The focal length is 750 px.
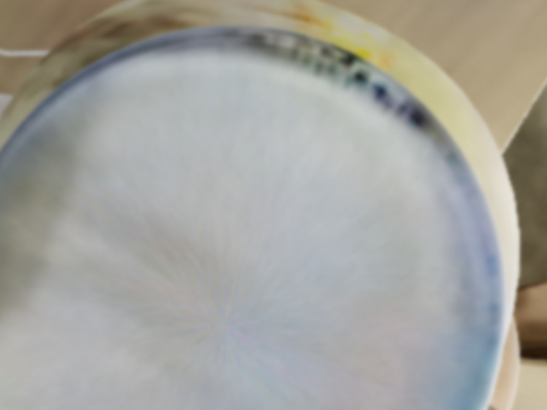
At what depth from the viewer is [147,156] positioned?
0.105 m

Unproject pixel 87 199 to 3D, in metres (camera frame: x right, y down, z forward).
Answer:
(-0.026, -0.001, 0.105)

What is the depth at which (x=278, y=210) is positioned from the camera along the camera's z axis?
4.16 inches

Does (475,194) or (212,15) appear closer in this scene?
(475,194)

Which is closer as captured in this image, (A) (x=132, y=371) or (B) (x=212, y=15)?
(A) (x=132, y=371)

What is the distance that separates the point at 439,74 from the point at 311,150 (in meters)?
0.044

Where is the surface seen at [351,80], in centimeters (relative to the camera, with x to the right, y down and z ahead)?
(1.1, -1.7, 10.6)

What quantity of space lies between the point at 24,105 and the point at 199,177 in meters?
0.045

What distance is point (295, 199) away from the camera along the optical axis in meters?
0.106

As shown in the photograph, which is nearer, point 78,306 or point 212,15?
point 78,306

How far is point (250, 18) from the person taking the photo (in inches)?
5.09

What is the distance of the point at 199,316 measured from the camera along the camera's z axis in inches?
4.16

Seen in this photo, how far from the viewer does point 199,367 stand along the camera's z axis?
106 millimetres

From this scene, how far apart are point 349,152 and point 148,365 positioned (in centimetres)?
4.1

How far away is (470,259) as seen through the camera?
0.107m

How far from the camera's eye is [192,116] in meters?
0.105

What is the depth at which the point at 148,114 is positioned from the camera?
10.5 centimetres

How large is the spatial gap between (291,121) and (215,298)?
0.027 m

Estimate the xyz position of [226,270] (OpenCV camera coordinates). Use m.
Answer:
(-0.007, 0.009, 0.106)

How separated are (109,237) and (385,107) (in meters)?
0.043

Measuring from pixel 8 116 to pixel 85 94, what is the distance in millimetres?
38
